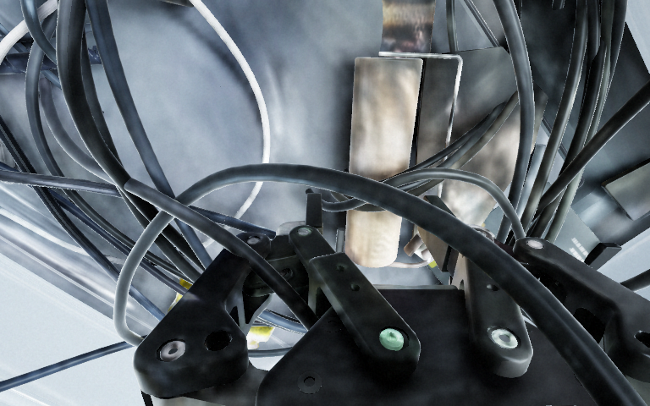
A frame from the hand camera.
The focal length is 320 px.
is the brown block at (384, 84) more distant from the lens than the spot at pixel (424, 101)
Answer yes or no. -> No.
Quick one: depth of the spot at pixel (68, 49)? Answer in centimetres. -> 8.8cm.
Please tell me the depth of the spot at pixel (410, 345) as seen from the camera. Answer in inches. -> 2.7in.
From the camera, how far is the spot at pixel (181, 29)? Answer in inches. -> 6.6in.
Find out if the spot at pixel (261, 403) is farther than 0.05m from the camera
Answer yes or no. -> Yes.
